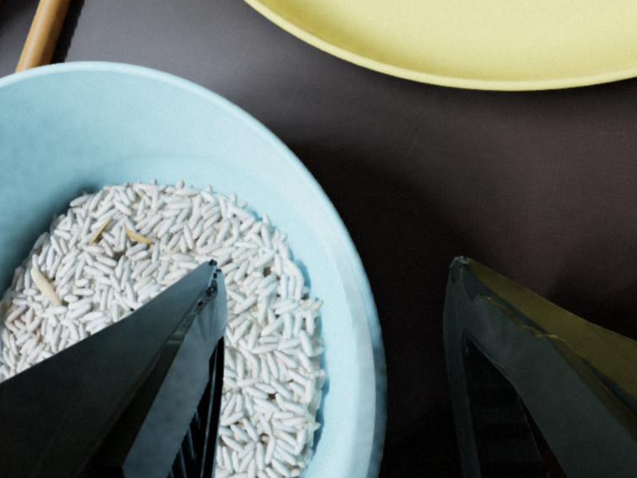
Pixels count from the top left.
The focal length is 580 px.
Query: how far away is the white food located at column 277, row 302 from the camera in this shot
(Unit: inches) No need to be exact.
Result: 5 in.
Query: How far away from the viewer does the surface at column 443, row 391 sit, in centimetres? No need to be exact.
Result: 14 cm.
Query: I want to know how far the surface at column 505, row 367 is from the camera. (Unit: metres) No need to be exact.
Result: 0.07 m.
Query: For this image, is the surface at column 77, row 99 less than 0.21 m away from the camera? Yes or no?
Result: Yes.
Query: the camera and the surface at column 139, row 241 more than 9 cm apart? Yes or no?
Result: Yes.
